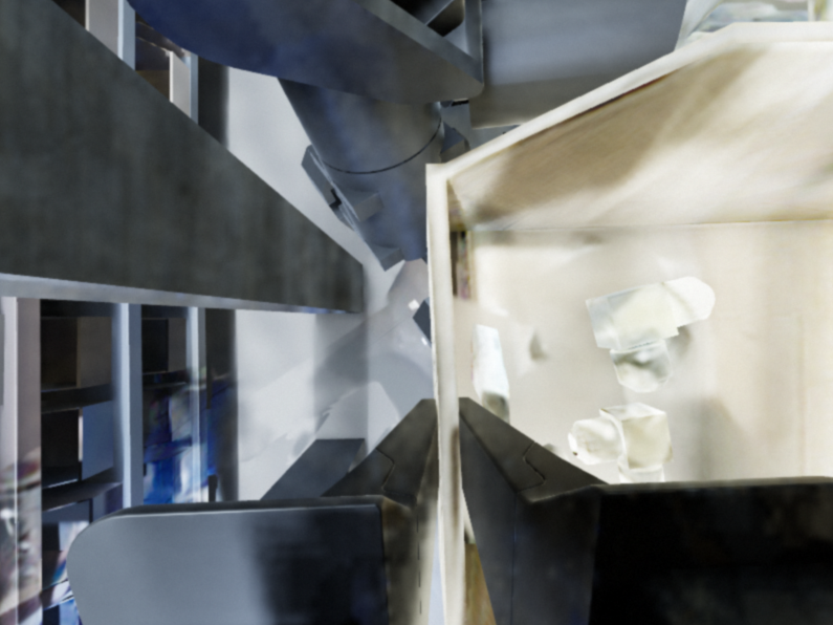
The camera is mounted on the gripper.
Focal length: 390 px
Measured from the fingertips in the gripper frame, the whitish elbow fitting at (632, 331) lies 2.7 inches to the right, 0.6 inches up and 1.1 inches forward.
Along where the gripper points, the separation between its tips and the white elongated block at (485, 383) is 1.4 inches.
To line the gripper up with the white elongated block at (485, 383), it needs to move 0.7 inches to the right.
